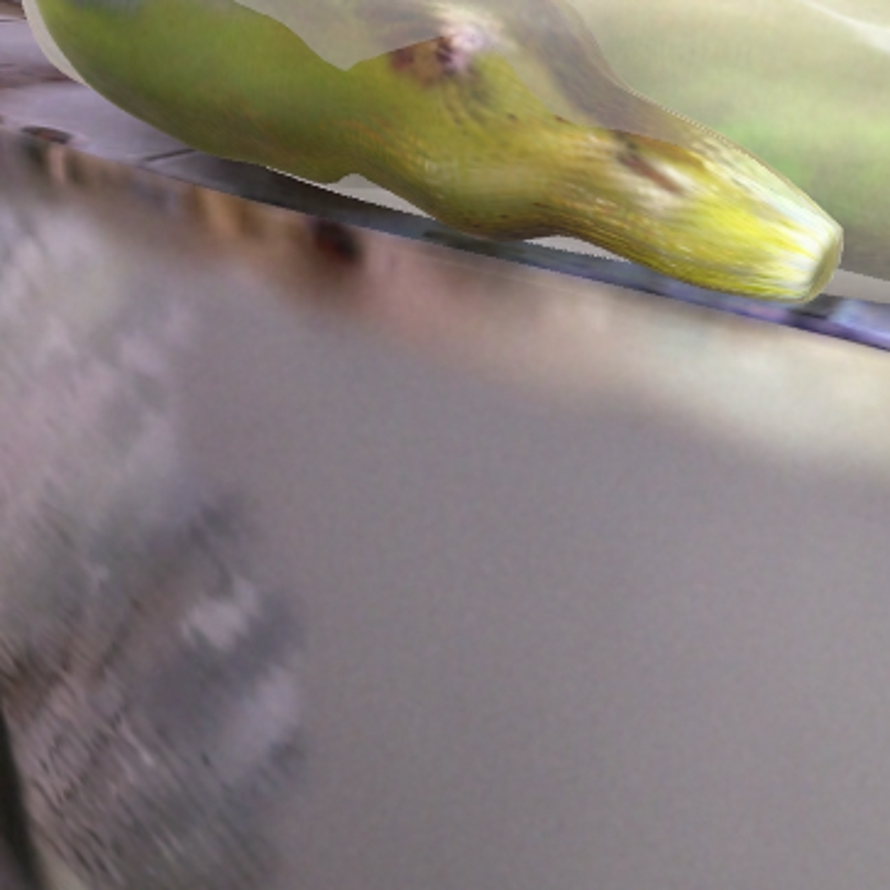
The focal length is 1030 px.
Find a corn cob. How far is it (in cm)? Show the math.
Position in the image: (463, 162)
Endpoints: (413, 205), (466, 36)
Span in the image = sqrt((466 - 413)**2 + (205 - 36)**2) = 177 px
Actual span ~ 2.6 cm
Distance from the camera = focal length * actual span / span in the image = 1030 * 2.6 / 177 = 15.1 cm
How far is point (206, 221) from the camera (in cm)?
21.8
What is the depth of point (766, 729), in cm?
18.6
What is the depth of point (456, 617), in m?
0.223
